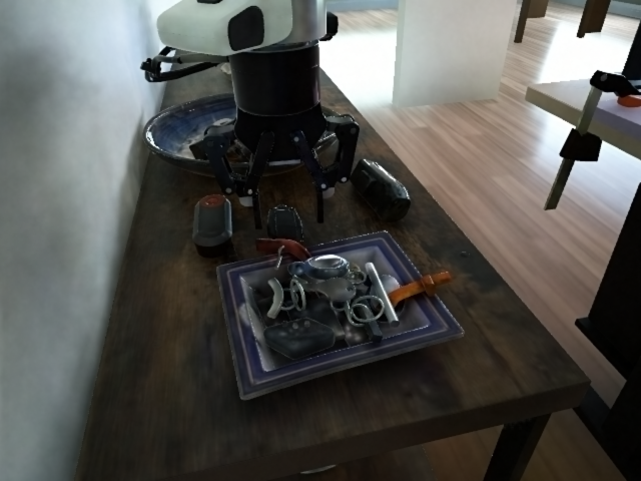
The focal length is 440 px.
* **the black rounded block at 213,208 distance from viewpoint:** 475 mm.
* **farthest of the surface at 301,270 and the surface at 149,155:** The surface at 149,155.
* **closer one (the surface at 375,448, the surface at 486,432):** The surface at 375,448.
* **the surface at 138,41 distance to camera:** 713 mm.
* **less depth (the surface at 587,353 vs the surface at 133,220):** The surface at 133,220.
* **real distance the surface at 375,448 to the black rounded block at 213,208:** 291 mm.
* **the surface at 301,270 distance from the surface at 486,432:** 949 mm.
